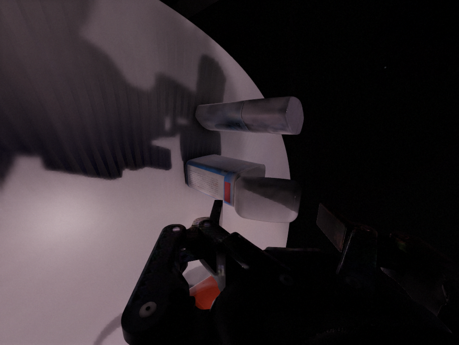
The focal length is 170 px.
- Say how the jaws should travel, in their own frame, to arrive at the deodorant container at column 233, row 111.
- left 3.3 centimetres; up 8.9 centimetres; forward 3.1 centimetres
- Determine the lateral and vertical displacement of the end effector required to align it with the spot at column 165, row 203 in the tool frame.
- left 11.5 centimetres; down 1.5 centimetres
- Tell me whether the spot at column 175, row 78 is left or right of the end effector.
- left
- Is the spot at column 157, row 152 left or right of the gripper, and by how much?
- left 11.6 centimetres
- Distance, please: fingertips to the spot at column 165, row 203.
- 12.1 centimetres
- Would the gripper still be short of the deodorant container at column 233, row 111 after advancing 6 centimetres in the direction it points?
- nope
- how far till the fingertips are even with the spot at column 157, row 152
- 3.2 centimetres
